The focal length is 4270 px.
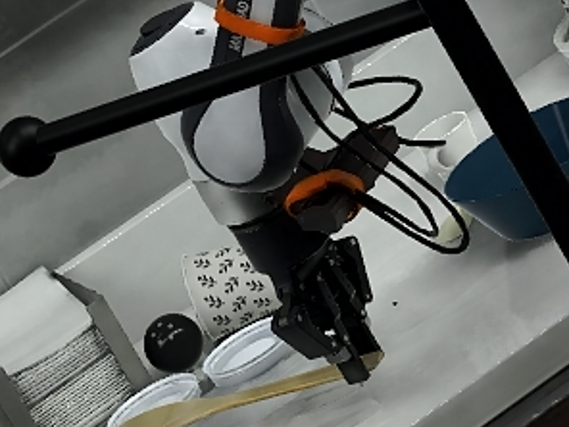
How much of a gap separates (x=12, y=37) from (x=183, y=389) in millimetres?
390

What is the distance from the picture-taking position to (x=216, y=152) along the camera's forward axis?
3425mm

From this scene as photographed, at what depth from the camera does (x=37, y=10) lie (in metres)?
4.079

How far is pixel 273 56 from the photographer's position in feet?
9.435

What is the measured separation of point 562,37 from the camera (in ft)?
13.710

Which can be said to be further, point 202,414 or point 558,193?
point 202,414

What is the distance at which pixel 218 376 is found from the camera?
12.791 feet

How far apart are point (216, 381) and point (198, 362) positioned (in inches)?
3.94

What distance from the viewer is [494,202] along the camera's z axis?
379.4 centimetres

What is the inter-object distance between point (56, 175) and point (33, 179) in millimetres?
23

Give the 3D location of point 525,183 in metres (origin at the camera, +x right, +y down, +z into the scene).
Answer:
(0.160, -0.020, 2.838)

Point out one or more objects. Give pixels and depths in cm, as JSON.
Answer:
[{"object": "napkins", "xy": [75, 356], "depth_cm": 395.5}, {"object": "wooden spoon", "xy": [162, 418], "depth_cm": 380.3}]

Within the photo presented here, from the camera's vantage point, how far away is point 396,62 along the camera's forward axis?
165.28 inches

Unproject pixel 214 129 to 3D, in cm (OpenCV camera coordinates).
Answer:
(-5.6, -6.7, 341.8)

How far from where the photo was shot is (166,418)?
3798 millimetres

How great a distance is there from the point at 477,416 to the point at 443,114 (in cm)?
65.5
